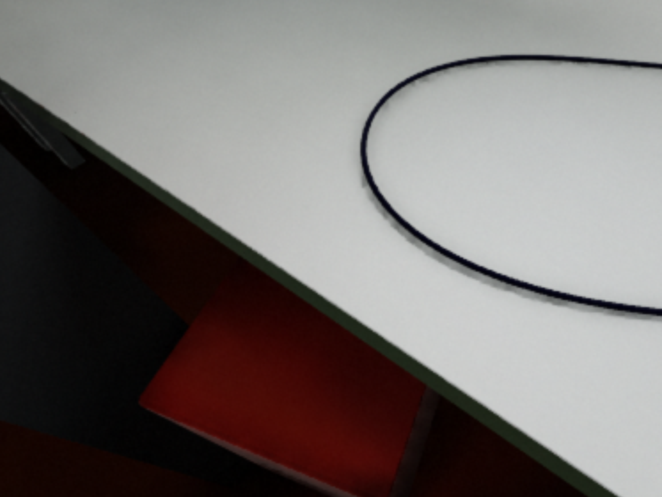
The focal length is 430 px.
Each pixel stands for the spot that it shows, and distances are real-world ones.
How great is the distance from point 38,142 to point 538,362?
163.8 centimetres

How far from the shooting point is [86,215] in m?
1.30

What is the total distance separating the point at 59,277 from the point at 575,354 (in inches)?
14.66

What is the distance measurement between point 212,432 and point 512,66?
39.3cm

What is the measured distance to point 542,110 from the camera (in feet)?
0.81

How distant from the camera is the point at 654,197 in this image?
19.9 centimetres

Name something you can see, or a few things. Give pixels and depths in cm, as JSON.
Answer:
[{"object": "looped black cable", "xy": [384, 203], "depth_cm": 21.9}]

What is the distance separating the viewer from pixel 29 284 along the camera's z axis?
1.208 ft

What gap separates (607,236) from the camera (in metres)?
0.19

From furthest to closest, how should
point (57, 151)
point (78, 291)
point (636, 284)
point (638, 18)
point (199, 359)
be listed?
1. point (57, 151)
2. point (199, 359)
3. point (78, 291)
4. point (638, 18)
5. point (636, 284)

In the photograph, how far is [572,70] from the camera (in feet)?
0.87

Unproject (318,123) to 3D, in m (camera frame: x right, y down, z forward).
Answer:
(-0.005, -0.077, 0.268)

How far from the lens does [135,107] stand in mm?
298

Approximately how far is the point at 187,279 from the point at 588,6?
1016 mm

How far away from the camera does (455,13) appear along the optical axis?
32.1cm

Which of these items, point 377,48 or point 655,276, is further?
point 377,48

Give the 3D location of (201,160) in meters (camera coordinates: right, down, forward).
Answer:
(-0.069, -0.050, 0.263)

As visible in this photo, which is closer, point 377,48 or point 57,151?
point 377,48
